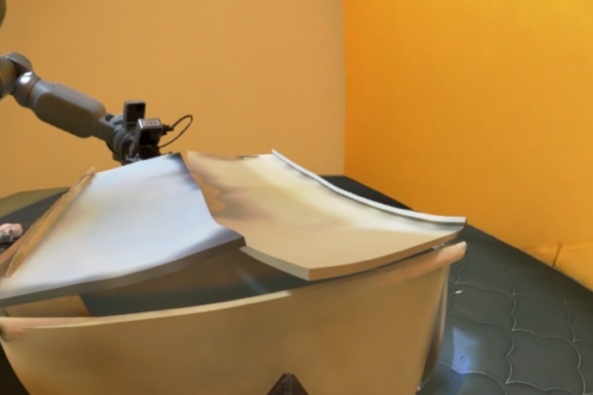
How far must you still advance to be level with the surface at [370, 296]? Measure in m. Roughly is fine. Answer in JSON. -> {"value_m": 0.02}
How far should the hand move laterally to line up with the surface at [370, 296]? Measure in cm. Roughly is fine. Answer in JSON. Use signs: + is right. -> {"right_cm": 3}
